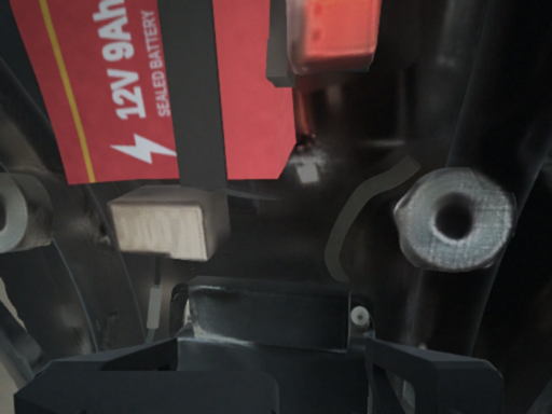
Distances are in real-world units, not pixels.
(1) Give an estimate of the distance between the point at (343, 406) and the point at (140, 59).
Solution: 202 mm
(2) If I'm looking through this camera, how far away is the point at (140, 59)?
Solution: 148 mm
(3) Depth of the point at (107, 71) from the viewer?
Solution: 153 mm
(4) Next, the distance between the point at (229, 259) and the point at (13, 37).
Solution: 174 mm
